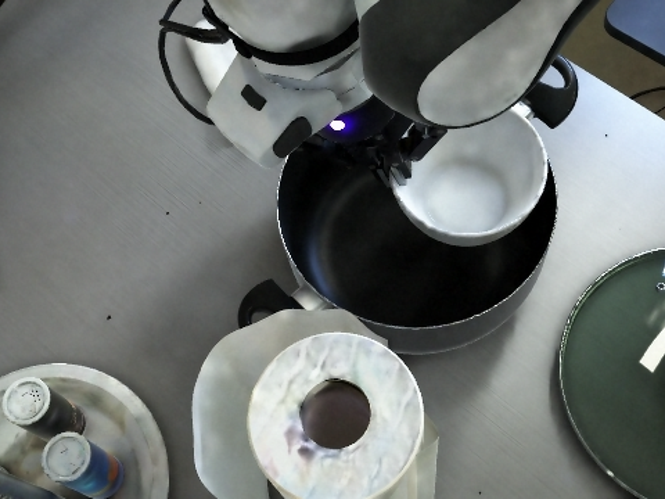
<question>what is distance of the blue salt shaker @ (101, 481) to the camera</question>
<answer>0.765 m</answer>
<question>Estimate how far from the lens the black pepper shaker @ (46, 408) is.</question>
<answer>0.748 m</answer>
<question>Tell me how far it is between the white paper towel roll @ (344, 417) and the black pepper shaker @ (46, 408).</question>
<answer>0.271 m</answer>
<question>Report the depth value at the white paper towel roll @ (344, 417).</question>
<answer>0.629 m</answer>
